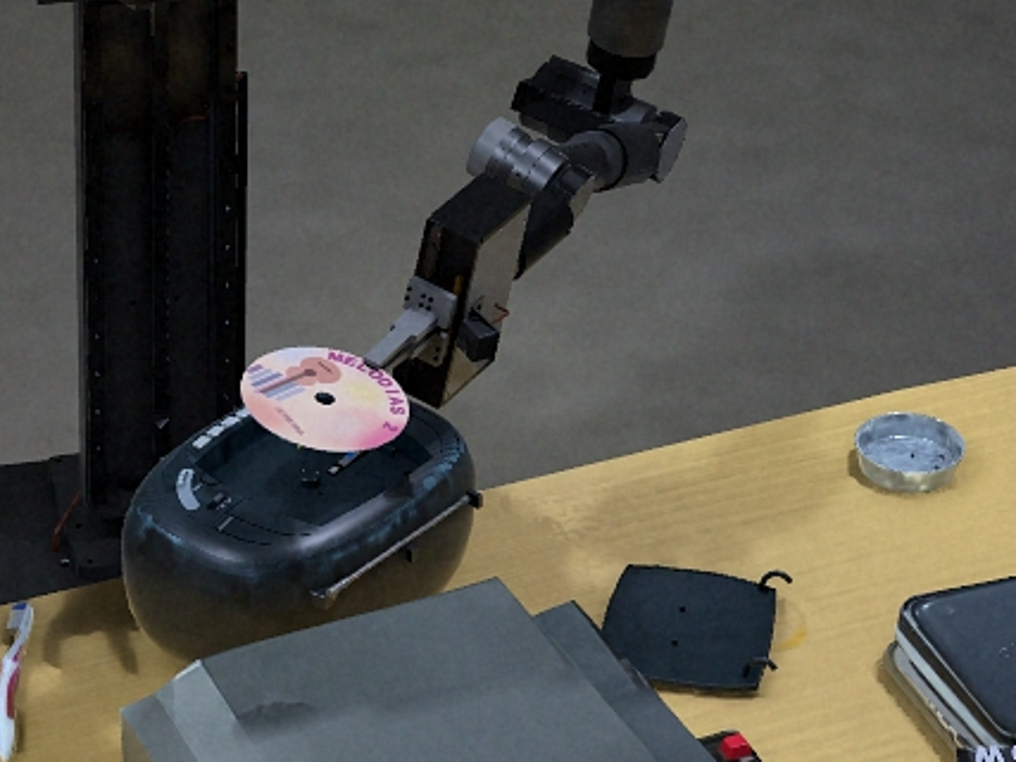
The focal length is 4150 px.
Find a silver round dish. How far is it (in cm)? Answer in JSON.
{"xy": [907, 451], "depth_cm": 335.8}
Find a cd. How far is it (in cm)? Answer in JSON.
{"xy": [374, 425], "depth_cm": 290.8}
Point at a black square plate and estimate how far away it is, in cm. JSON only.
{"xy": [710, 634], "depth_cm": 313.5}
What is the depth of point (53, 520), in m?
3.913
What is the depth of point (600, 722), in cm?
270.0
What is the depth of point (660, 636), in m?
3.130
